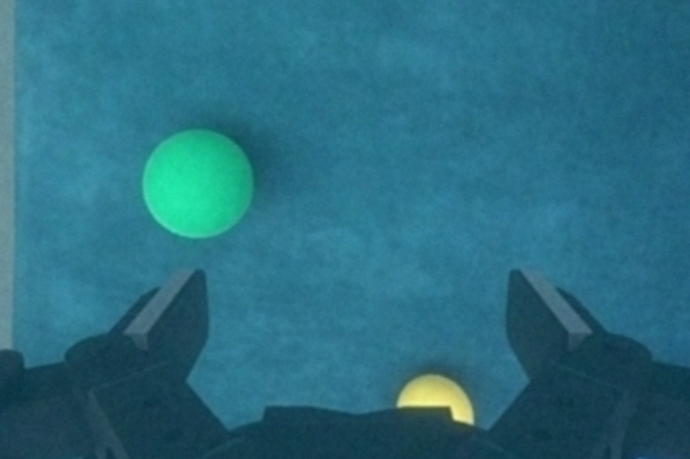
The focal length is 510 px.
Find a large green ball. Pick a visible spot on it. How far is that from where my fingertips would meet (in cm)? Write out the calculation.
Where the fingertips would meet: at (357, 292), depth: about 15.2 cm
Large green ball: at (214, 173), depth: about 27.8 cm
Ahead = object depth - fingertip depth = 27.8 - 15.2 = 12.6 cm
Right of the fingertips: about -7.7 cm
Down from the fingertips: about -3.6 cm
Total distance = sqrt(ahead^2 + right^2 + down^2) = sqrt(12.6^2 + (-7.7)^2 + (-3.6)^2) = 15.2 cm
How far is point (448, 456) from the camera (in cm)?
7.4
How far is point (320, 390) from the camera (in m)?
0.37
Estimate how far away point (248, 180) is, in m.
0.30
